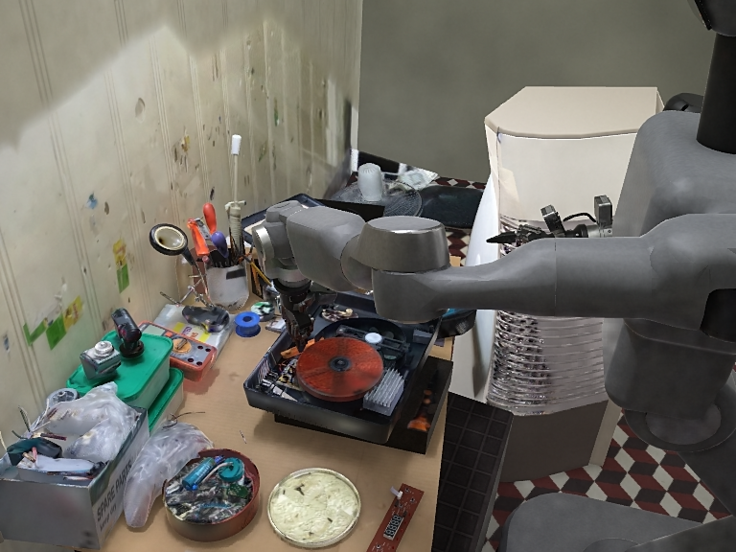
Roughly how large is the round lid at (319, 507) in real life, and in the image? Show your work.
Physical span ≈ 15.1 cm
Edges: (267, 507), (360, 507)
Span in pixels = 360 - 267 = 93 px
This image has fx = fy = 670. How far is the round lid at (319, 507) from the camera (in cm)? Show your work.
Distance from the camera = focal length · physical span / span in pixels = 670 · 15.1 / 93 = 108.8 cm
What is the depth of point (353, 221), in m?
0.89
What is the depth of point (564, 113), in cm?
151.3
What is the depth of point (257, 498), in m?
1.08
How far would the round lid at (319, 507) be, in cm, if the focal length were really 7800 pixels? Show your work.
Distance from the camera = focal length · physical span / span in pixels = 7800 · 15.1 / 93 = 1266.5 cm
